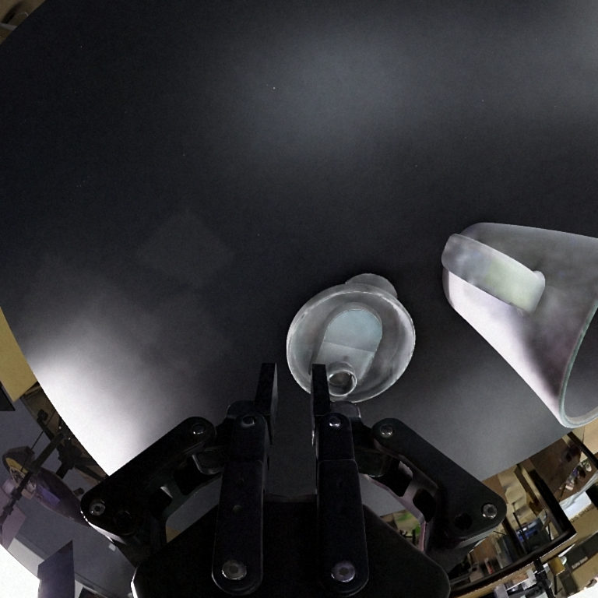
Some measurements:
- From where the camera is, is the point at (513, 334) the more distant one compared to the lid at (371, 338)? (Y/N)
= N
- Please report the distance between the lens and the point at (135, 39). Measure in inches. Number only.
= 5
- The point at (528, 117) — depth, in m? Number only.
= 0.14
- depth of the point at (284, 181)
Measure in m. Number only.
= 0.17
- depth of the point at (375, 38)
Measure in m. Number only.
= 0.13
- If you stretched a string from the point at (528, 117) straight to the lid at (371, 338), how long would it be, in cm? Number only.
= 21
